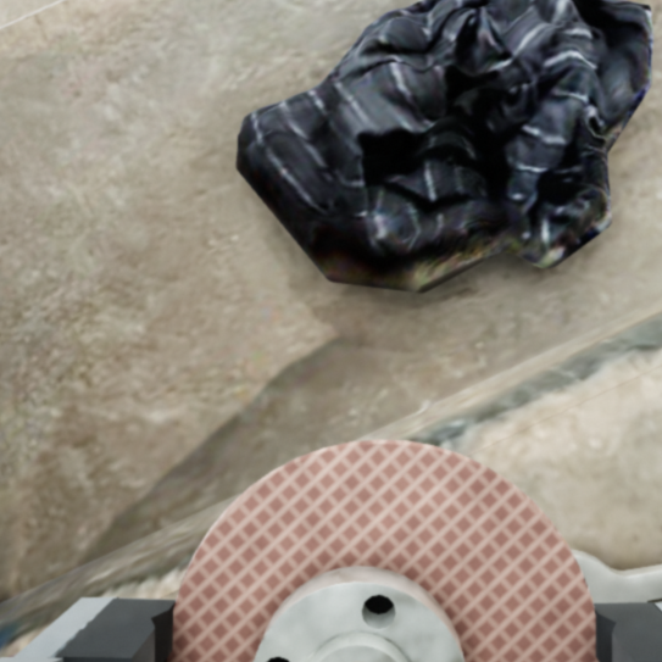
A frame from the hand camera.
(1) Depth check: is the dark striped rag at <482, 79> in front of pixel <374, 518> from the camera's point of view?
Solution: No
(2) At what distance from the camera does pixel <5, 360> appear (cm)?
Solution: Around 25.6 cm
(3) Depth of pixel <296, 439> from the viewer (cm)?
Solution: Around 23.5 cm
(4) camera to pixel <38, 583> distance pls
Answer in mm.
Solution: Around 245 mm
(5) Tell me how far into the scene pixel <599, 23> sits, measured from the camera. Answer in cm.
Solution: Around 18.4 cm
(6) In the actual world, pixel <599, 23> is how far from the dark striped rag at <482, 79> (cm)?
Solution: Around 5.1 cm
